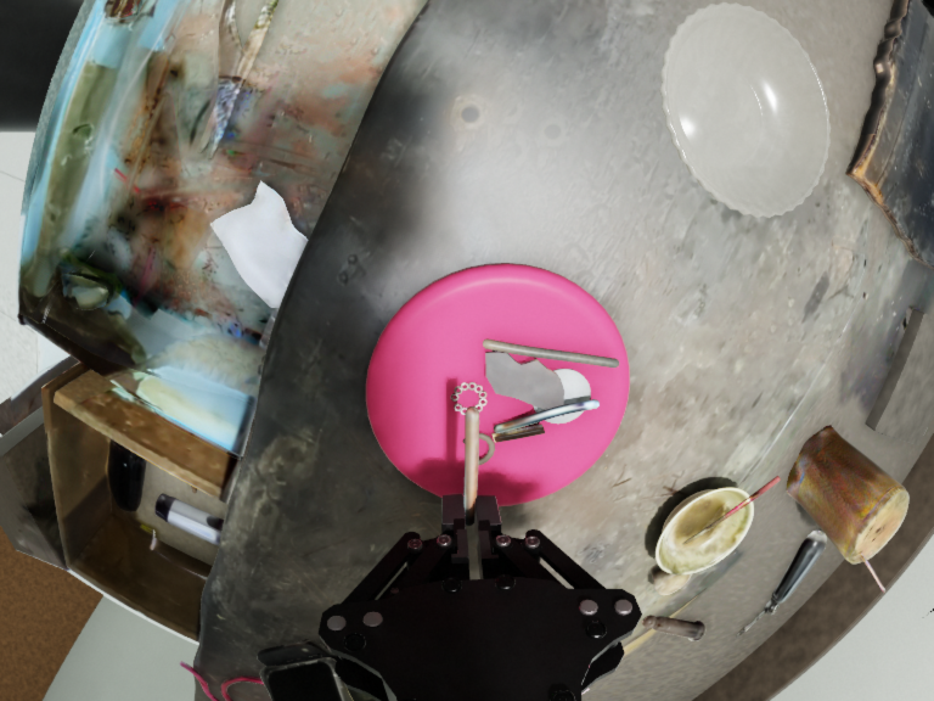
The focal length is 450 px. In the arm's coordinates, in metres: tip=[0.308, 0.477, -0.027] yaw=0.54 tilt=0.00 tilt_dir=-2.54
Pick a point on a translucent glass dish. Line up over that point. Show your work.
Translucent glass dish: at (737, 116)
Going straight down, the gripper lands at: (464, 454)
Gap right in the picture ≈ 0.122 m
Gap up in the picture ≈ 0.167 m
Picture right, in the arm's axes = (cos(yaw), sin(yaw)) = (cos(0.54), sin(0.54)) = (0.858, 0.514)
Picture up, in the arm's axes = (-sin(yaw), cos(yaw)) = (-0.514, 0.858)
Move = gap right × picture right + gap up × picture up = 0.122 × (0.858, 0.514) + 0.167 × (-0.514, 0.858) = (0.019, 0.206) m
Target = tip + move = (0.308, 0.477) + (0.019, 0.206) = (0.327, 0.683) m
Length of the move = √(0.019² + 0.206²) = 0.207 m
Lined up before the move (within 0.02 m)? 0.207 ≥ 0.02, so no
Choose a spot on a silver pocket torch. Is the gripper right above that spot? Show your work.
Silver pocket torch: at (191, 514)
Going straight down, the gripper lands at: (464, 454)
Gap right in the picture ≈ -0.250 m
Gap up in the picture ≈ -0.154 m
Picture right, in the arm's axes = (cos(yaw), sin(yaw)) = (cos(0.54), sin(0.54)) = (0.858, 0.514)
Picture up, in the arm's axes = (-sin(yaw), cos(yaw)) = (-0.514, 0.858)
Move = gap right × picture right + gap up × picture up = -0.250 × (0.858, 0.514) + (-0.154) × (-0.514, 0.858) = (-0.135, -0.261) m
Target = tip + move = (0.308, 0.477) + (-0.135, -0.261) = (0.173, 0.216) m
Length of the move = √((-0.135)² + (-0.261)²) = 0.294 m
Lined up (within 0.02 m)? 0.294 ≥ 0.02, so no
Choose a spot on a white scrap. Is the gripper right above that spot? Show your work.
White scrap: at (257, 248)
Going straight down, the gripper lands at: (464, 454)
Gap right in the picture ≈ -0.127 m
Gap up in the picture ≈ 0.086 m
Picture right, in the arm's axes = (cos(yaw), sin(yaw)) = (cos(0.54), sin(0.54)) = (0.858, 0.514)
Picture up, in the arm's axes = (-sin(yaw), cos(yaw)) = (-0.514, 0.858)
Move = gap right × picture right + gap up × picture up = -0.127 × (0.858, 0.514) + 0.086 × (-0.514, 0.858) = (-0.153, 0.009) m
Target = tip + move = (0.308, 0.477) + (-0.153, 0.009) = (0.155, 0.486) m
Length of the move = √((-0.153)² + 0.009²) = 0.153 m
Lined up (within 0.02 m)? 0.153 ≥ 0.02, so no
